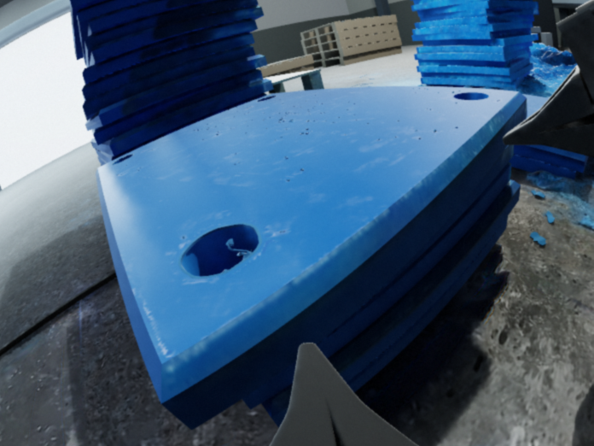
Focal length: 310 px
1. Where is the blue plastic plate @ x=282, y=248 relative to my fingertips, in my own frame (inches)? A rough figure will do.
left by 0 in; up by 1 in; forward by 2 in
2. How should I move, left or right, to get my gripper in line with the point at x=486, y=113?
right
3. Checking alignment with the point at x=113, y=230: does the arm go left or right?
left
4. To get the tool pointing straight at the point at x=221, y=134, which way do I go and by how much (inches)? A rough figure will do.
left by 3 in; up by 1 in
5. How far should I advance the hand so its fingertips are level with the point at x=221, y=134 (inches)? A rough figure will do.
~12 in
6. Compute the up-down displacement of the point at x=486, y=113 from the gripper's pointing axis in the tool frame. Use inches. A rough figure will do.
up by 3 in
